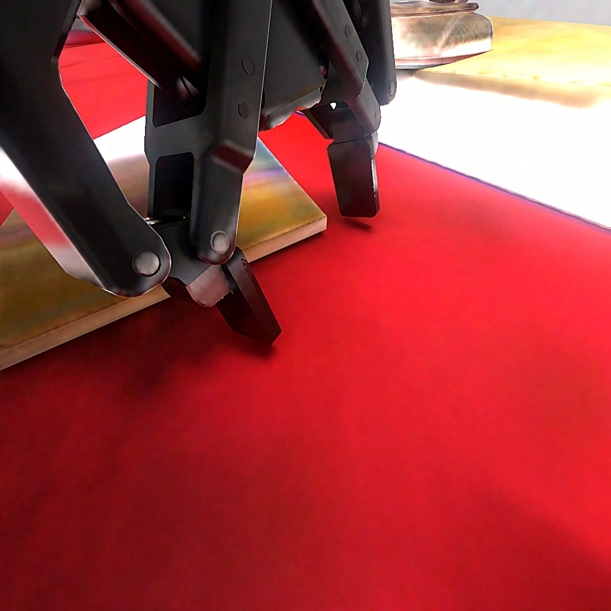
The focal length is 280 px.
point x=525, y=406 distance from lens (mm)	96
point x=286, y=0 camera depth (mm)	75
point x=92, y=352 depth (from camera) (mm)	113
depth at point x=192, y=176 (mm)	83
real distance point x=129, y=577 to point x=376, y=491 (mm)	68
